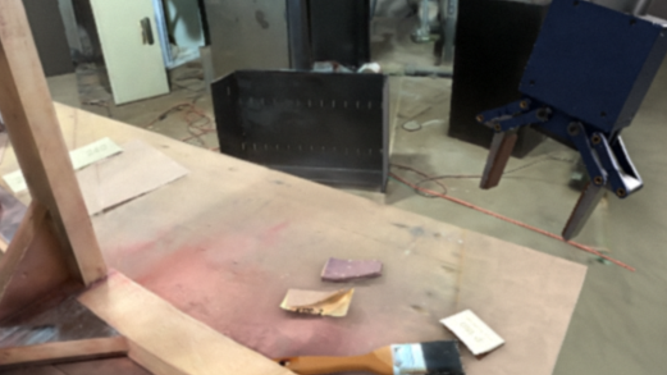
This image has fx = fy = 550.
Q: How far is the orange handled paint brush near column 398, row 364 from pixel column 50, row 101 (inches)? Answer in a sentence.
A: The real-world distance between the orange handled paint brush near column 398, row 364 and pixel column 50, row 101 is approximately 16.2 inches.
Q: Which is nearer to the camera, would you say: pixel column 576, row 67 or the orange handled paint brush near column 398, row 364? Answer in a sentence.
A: Of pixel column 576, row 67 and the orange handled paint brush near column 398, row 364, the camera is closer to pixel column 576, row 67.
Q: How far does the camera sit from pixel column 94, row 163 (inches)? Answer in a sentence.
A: Pixel column 94, row 163 is at a depth of 36.3 inches.
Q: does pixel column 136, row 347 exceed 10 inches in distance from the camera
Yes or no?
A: Yes.
